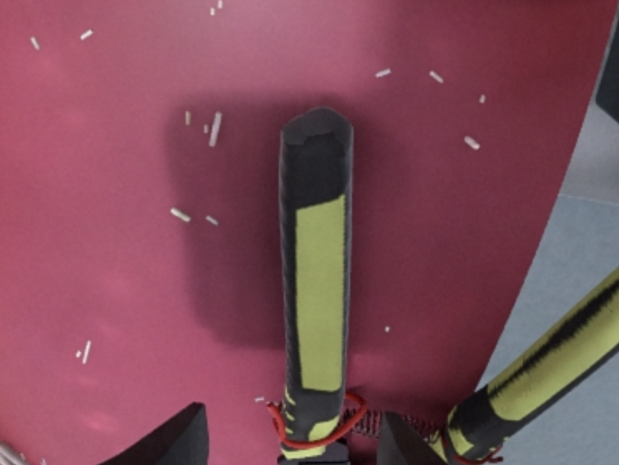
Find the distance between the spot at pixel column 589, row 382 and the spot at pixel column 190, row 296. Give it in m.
approx. 1.385 m
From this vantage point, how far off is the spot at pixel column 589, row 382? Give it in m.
approx. 1.213 m
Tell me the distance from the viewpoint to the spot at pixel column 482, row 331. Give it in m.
approx. 0.143 m
